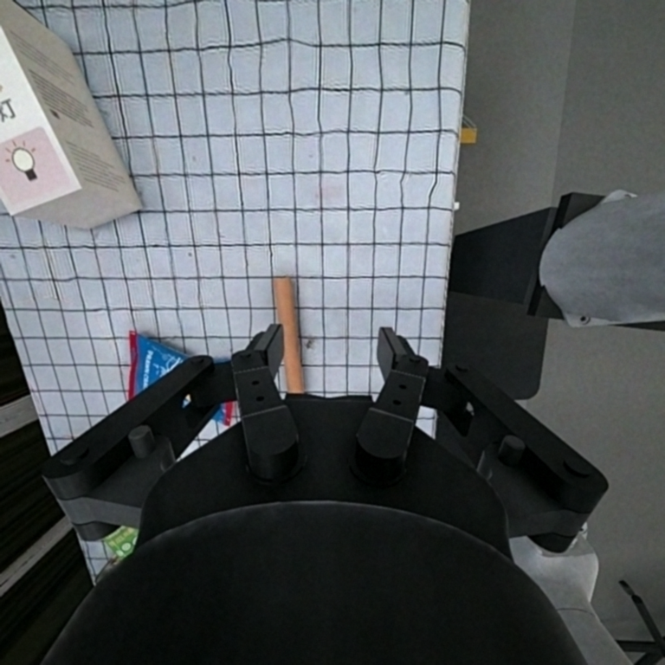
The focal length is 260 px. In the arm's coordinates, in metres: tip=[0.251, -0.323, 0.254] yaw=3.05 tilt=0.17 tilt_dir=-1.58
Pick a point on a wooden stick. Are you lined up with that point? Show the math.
Wooden stick: pixel (288, 308)
Spot straight below the gripper: (334, 298)
Gap right in the picture ≈ -0.067 m
Gap up in the picture ≈ -0.014 m
Picture right, in the arm's axes = (cos(yaw), sin(yaw)) = (cos(3.05), sin(3.05)) = (-0.996, 0.091)
Picture up, in the arm's axes = (-sin(yaw), cos(yaw)) = (-0.091, -0.996)
Move = gap right × picture right + gap up × picture up = -0.067 × (-0.996, 0.091) + (-0.014) × (-0.091, -0.996) = (0.068, 0.008) m
Goal = tip + move = (0.251, -0.323) + (0.068, 0.008) = (0.319, -0.315) m
Length of the move = √(0.068² + 0.008²) = 0.068 m
Lined up (within 0.02 m)? 0.068 ≥ 0.02, so no
